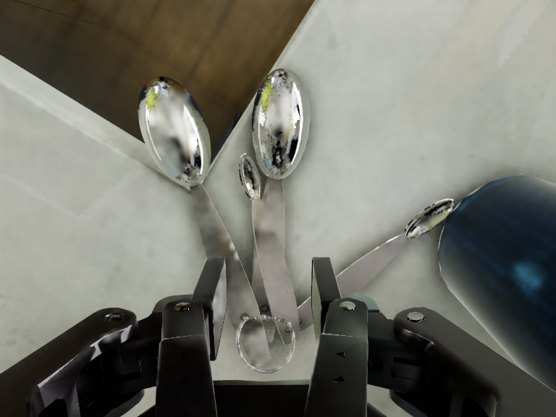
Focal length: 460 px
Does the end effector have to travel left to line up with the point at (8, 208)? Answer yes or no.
Yes
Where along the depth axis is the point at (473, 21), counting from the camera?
Approximately 21 cm
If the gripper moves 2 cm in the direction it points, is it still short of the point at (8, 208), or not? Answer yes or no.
Yes
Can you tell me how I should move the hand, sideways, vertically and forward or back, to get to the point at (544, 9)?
Right: 12 cm / up: 10 cm / forward: 6 cm
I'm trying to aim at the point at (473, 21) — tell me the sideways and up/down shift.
Right: 9 cm / up: 10 cm
